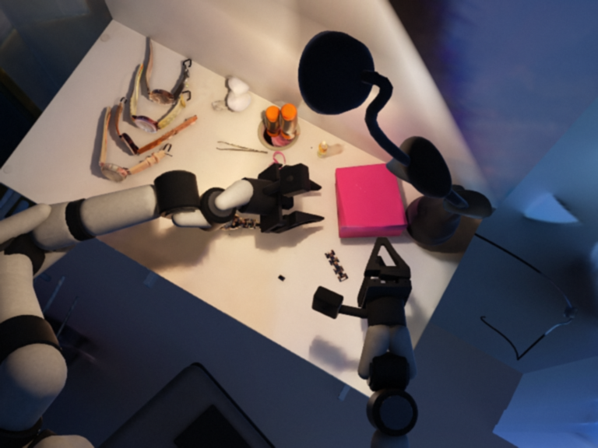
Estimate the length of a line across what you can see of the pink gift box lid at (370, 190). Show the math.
Actual size ≈ 11.1 cm
Edge pixels: (368, 164), (373, 230)
Size in the image = √((373 − 368)² + (230 − 164)²) = 66 px
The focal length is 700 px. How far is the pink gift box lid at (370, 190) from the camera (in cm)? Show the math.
Distance from the camera = focal length × actual size / size in the image = 700 × 11.1 / 66 = 117.7 cm
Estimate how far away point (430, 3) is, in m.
0.780
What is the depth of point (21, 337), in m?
0.888
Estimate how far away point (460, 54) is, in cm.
83.6
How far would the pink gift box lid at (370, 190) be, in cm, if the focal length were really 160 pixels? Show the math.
Distance from the camera = focal length × actual size / size in the image = 160 × 11.1 / 66 = 26.9 cm
